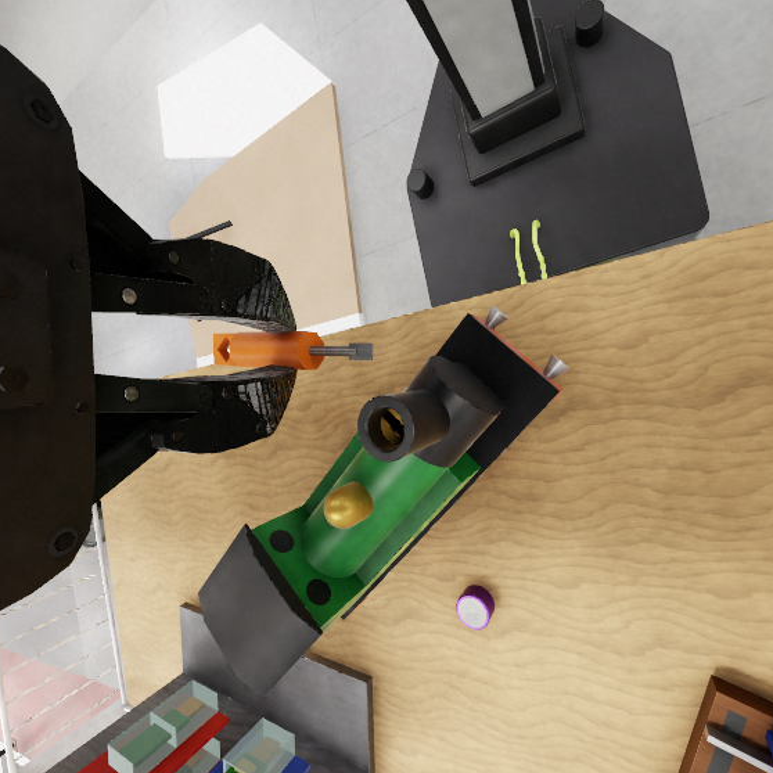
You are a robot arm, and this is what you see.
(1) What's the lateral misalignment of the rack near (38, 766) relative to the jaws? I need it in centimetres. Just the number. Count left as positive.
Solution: 25.7
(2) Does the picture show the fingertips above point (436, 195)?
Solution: no
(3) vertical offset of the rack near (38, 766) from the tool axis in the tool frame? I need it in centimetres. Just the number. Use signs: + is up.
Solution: -34.2
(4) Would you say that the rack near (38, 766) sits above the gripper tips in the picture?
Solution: no
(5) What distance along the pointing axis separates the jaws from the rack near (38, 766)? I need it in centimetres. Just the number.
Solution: 7.0
